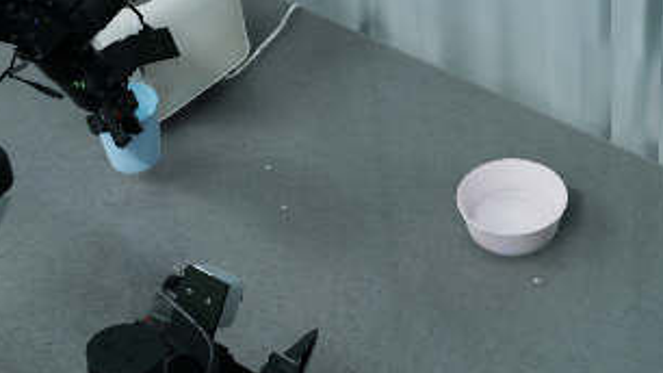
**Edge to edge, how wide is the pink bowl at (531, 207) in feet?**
I'd say 0.4 feet.

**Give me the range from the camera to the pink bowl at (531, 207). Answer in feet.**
It's about 5.9 feet away.

